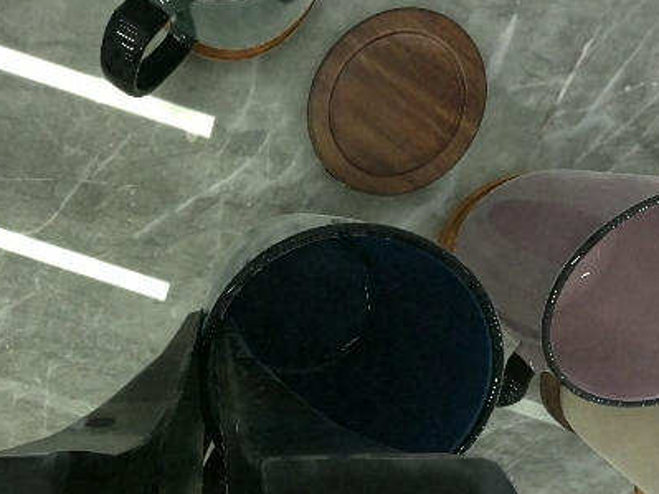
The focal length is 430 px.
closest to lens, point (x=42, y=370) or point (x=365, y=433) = Point (x=365, y=433).
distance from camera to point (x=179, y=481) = 0.07 m.
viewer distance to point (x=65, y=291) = 0.23 m.
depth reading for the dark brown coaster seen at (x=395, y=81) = 0.25 m.
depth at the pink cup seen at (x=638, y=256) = 0.26 m.
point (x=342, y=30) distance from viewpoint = 0.24 m.
